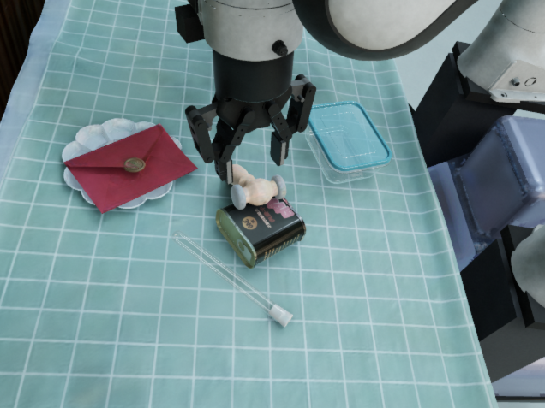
So how far is the clear glass tube at (x=263, y=299) from the blue lid at (x=344, y=130)? (Unit: millimeters) Answer in JSON. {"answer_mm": 326}
Is it more than 1000 mm from the camera to the red envelope at (x=131, y=170)? Answer in JSON. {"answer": false}
Need depth of the clear glass tube at (x=263, y=299) from the camera. (Unit: millimeters) Answer in JSON. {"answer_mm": 644}
Distance from camera: which is greater, the clear plastic container at (x=326, y=165) or the point at (x=267, y=41)? Answer in JSON. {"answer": "clear plastic container at (x=326, y=165)"}
How far into the scene is the point at (x=119, y=50), counting from the camera? (Unit: millimeters) Answer in JSON. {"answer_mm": 904}
